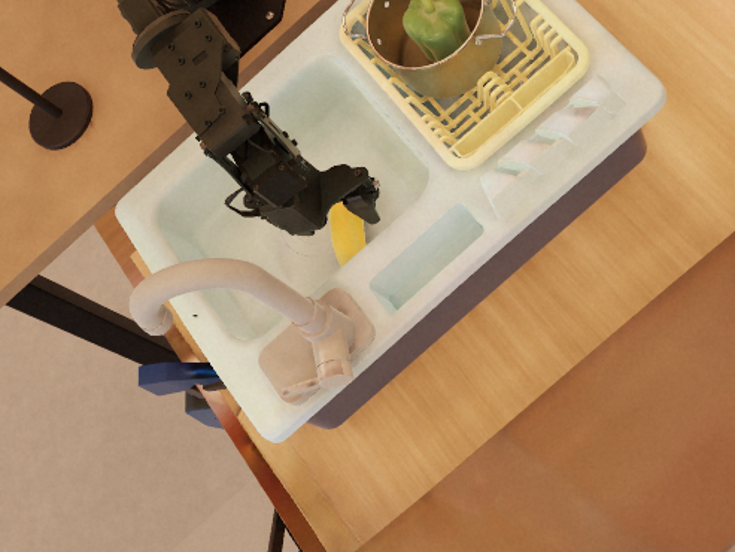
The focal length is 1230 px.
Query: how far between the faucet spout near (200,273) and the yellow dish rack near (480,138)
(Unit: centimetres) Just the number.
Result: 27.7
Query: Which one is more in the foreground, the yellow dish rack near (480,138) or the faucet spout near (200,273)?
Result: faucet spout
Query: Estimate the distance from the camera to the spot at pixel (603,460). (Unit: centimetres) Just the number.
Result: 80.4
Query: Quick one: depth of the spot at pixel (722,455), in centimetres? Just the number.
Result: 77.5
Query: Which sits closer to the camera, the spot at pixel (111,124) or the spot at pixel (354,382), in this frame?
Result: spot at pixel (354,382)
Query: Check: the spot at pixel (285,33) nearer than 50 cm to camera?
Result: No
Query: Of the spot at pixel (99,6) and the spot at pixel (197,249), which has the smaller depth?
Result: spot at pixel (197,249)
